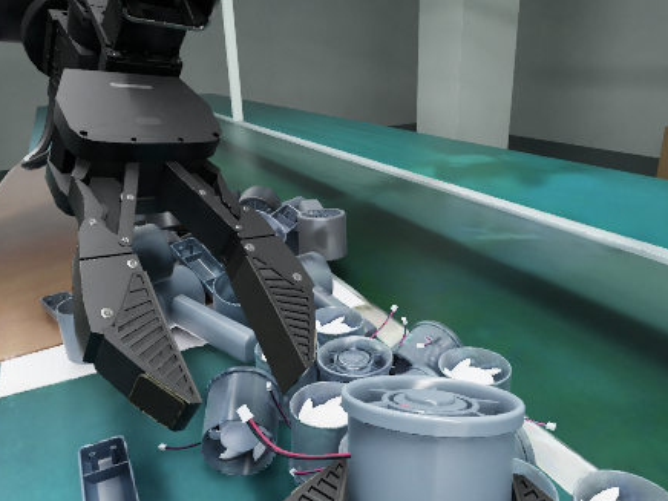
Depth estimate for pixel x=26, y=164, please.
It's about 31.7 cm away.

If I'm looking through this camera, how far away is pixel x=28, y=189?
126.8 cm, roughly.

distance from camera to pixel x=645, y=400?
It's about 47.3 cm away.

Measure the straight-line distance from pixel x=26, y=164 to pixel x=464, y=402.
I'd say 28.0 cm.

